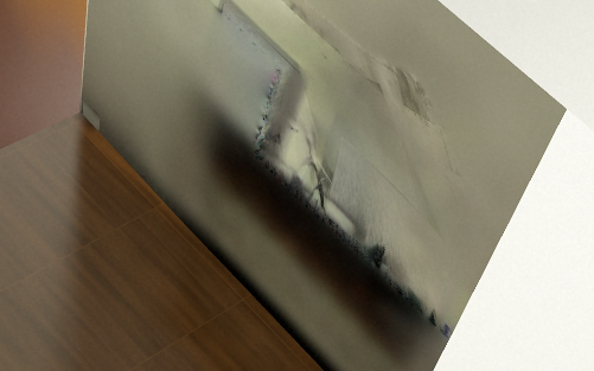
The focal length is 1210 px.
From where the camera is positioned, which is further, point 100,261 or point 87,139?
point 87,139

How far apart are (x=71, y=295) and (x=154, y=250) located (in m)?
0.369

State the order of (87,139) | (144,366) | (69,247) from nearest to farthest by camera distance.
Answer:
(144,366) → (69,247) → (87,139)

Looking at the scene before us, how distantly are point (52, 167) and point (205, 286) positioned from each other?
0.785 metres

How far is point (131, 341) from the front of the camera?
4297 millimetres

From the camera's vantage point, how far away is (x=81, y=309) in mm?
4346

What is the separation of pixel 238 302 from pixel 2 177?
1.031 meters

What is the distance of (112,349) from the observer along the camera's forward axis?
4.265 m

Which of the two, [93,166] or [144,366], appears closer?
[144,366]

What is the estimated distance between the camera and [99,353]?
424.3cm

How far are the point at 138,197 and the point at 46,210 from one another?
351mm

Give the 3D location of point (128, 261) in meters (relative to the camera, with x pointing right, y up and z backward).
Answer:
(-0.624, -0.282, -4.521)

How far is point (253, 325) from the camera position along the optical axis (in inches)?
174.69

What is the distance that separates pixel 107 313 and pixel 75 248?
30.9 cm

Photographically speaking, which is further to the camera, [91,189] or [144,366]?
[91,189]

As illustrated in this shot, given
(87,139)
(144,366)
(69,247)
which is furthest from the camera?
(87,139)

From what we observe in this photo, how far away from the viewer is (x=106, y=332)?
430.4cm

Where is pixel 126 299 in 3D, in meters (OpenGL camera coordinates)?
(-0.617, -0.412, -4.410)

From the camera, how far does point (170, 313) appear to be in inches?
173.42

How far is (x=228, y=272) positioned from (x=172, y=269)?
0.209 metres

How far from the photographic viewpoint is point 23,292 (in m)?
4.350

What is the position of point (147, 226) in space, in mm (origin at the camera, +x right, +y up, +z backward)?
(-568, -158, -4640)

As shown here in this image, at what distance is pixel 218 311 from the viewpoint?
4.450 metres
